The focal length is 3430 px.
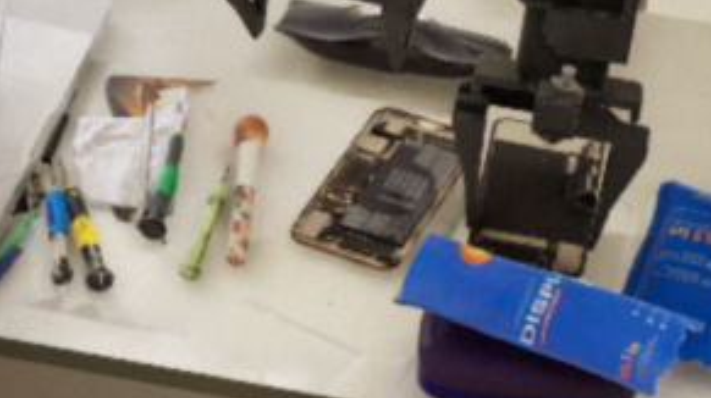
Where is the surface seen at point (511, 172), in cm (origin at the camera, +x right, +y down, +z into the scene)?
(9.8, -1.7, 215.3)

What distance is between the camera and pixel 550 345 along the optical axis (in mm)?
1999

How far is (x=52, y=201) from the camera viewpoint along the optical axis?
2.15 m

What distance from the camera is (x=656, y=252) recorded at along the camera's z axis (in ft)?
7.03

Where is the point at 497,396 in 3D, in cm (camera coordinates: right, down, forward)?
(8.4, 11.7, 202.4)

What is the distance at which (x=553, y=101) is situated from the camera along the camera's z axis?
1.98 m

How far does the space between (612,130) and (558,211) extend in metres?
0.09

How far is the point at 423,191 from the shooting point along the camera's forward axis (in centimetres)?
218.9

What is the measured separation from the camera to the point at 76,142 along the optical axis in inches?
87.08

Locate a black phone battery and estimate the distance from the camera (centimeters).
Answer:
(392, 201), 217.9 centimeters

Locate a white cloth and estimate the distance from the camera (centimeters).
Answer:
[101, 169], 219.2 centimeters

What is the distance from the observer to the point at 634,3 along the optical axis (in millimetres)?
2041

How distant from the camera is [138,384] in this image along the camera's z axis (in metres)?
2.11

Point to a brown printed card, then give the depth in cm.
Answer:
(120, 106), 224.6 cm

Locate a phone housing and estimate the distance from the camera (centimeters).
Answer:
(323,238), 215.3 centimeters
